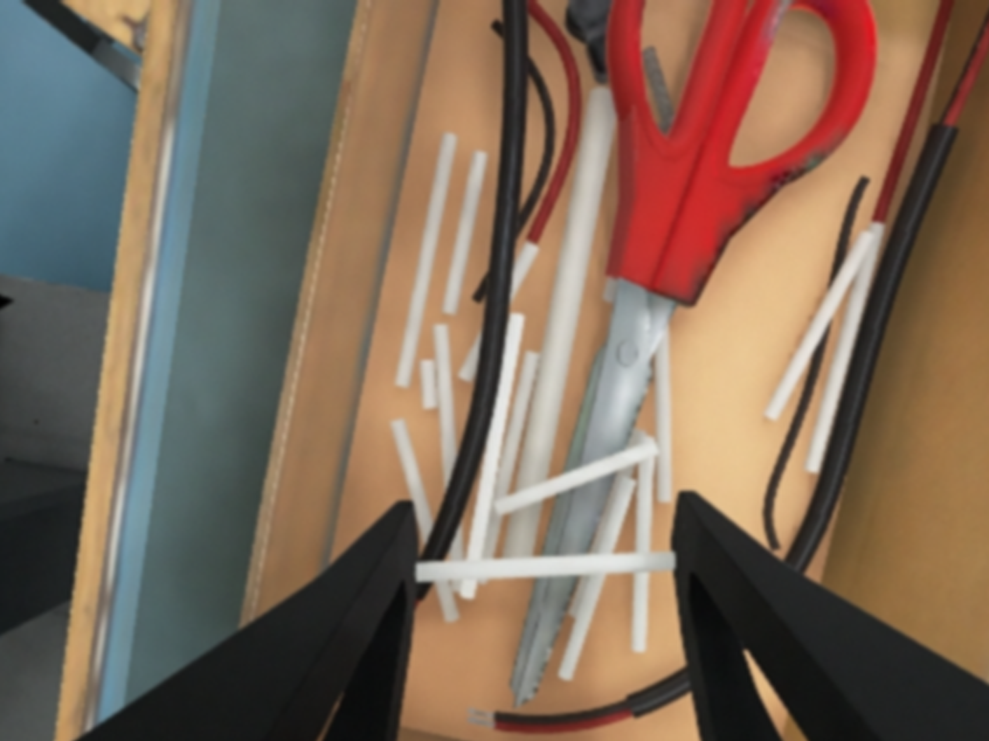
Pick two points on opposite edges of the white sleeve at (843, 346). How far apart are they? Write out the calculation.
Real size ≈ 6.1 cm
Endpoints: (810, 471), (877, 222)
Apparent size = √((877 − 810)² + (471 − 222)²) = 258 px
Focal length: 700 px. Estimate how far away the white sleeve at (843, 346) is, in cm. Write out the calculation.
Distance = focal length × real size / apparent size = 700 × 6.1 / 258 = 16.6 cm
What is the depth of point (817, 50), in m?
0.167
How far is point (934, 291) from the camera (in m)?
0.155
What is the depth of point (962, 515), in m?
0.134
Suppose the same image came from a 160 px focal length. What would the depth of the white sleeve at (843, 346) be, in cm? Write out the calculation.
Distance = focal length × real size / apparent size = 160 × 6.1 / 258 = 3.8 cm
